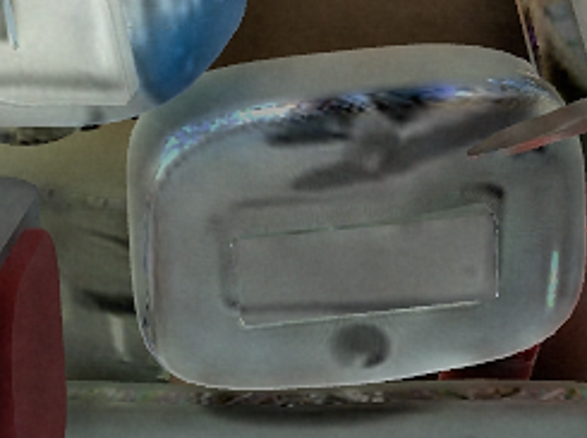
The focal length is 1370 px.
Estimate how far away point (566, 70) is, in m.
0.185
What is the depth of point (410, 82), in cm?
17.1
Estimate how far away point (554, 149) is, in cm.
17.1
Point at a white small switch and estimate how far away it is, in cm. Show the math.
Location: (298, 230)
Edge pixels: (129, 235), (586, 197)
Size in the image = √((586 - 129)² + (235 - 197)²) = 459 px
Actual size ≈ 5.8 cm
Distance = focal length × actual size / size in the image = 1370 × 5.8 / 459 = 17.3 cm
